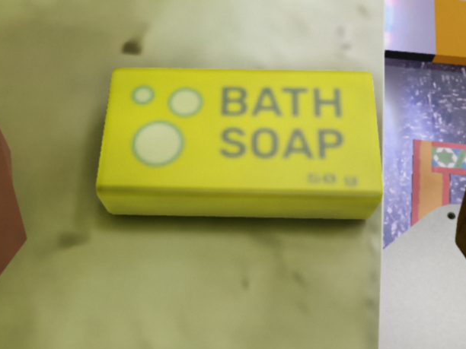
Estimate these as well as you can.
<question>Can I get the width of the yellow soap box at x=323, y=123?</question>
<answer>1.5 inches.</answer>
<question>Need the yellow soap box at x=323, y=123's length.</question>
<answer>2.7 inches.</answer>
